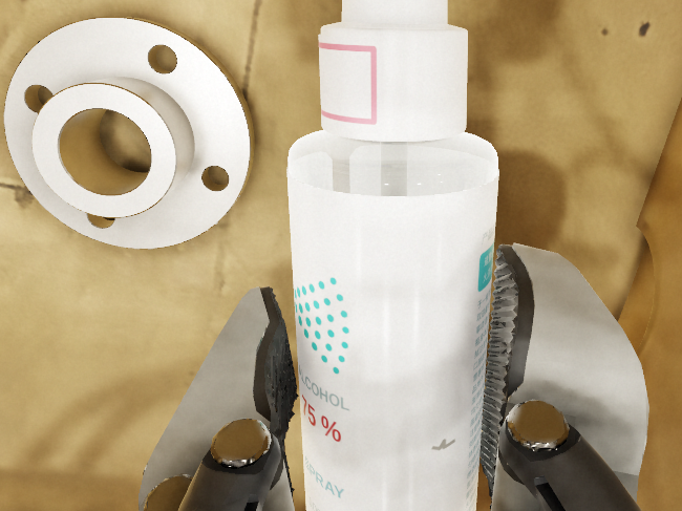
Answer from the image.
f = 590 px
Moving straight along its axis, the tool tip reaches the level of the metal flange at (121, 54) after 1.5 in.
To grasp the metal flange at (121, 54), the jaws have to slide left.
